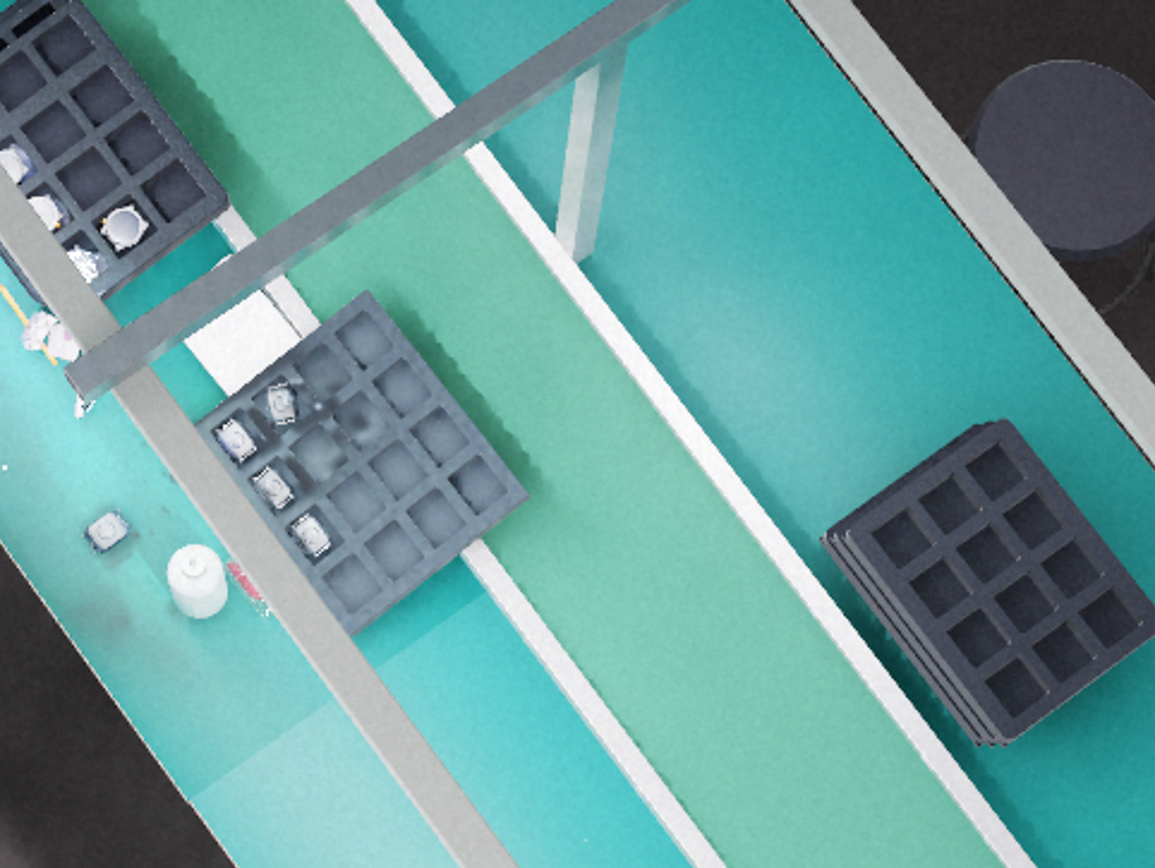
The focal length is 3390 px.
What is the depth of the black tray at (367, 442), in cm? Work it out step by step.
Physical size ~ 35.7 cm
Edges: (278, 359), (441, 567)
Size in pixels = sqrt((441 - 278)**2 + (567 - 359)**2) = 264 px
Distance from the camera = focal length * physical size / size in pixels = 3390 * 35.7 / 264 = 458.4 cm
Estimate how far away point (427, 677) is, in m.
4.491
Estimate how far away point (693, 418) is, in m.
4.605
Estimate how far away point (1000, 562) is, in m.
4.500
